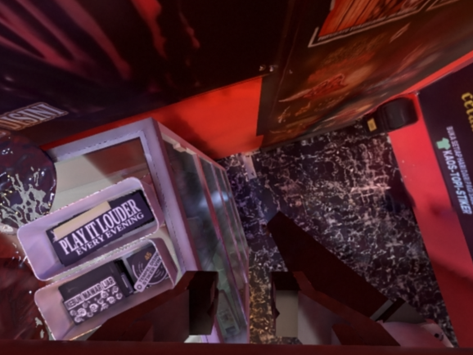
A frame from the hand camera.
the rose stickers at (x=87, y=302) depth (from camera)	10.7 inches.
the long lettered sticker at (x=118, y=226) maximum length	6.3 inches.
larger camera distance the white sticker tray at (x=35, y=235) or the black rounded block at (x=403, y=113)	The black rounded block.
the long lettered sticker at (x=118, y=226) z distance from camera	10.5 inches.
required jaw opening for the long lettered sticker at (x=118, y=226)	1.8 inches.
